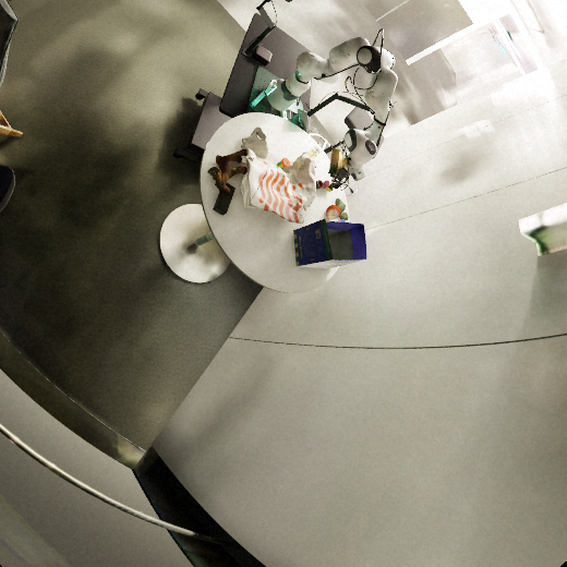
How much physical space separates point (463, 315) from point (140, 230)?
1984 millimetres

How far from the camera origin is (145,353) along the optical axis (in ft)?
6.124

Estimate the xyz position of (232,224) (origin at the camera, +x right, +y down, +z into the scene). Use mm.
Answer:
(-202, -234, 1163)

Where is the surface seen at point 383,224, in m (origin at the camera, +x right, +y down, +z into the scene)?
(0.696, -0.398, 1.976)

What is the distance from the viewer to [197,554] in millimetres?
978

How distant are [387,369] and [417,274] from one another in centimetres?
53.4

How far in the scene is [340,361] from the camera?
1368mm

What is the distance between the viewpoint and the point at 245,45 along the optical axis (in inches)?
55.96

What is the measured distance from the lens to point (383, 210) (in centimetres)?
210.3

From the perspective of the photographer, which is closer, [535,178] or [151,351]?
[535,178]

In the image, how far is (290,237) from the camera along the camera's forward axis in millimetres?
1354

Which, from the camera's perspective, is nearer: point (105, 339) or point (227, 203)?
point (227, 203)

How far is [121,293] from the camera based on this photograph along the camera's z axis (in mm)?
1799

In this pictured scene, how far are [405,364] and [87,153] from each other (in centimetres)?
228.7

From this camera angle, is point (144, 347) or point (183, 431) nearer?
point (183, 431)

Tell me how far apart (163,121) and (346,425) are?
241.7cm

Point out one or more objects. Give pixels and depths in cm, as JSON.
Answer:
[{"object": "white striped bag", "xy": [287, 193], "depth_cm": 130.7}]

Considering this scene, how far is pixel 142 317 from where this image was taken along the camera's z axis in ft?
6.163
